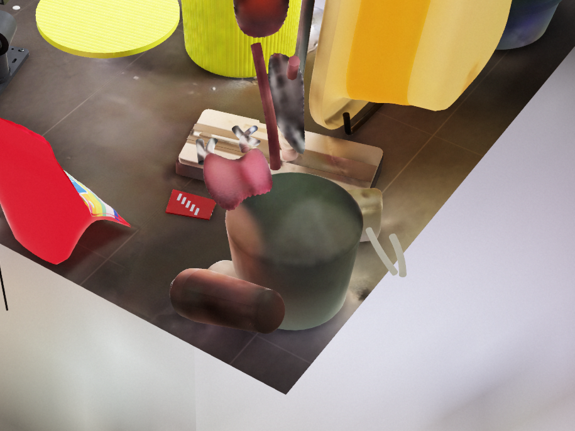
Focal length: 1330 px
Using depth, how far is the yellow baby bathtub at [414, 20] from the laundry detergent bag at [29, 202], in m? Round it. Number only.
0.7
How far off is the laundry detergent bag from whoever took this picture, in m? Round it. Number only.
2.2
What's the camera depth reading for the small red packet, in m? Round it. Number only.
2.4
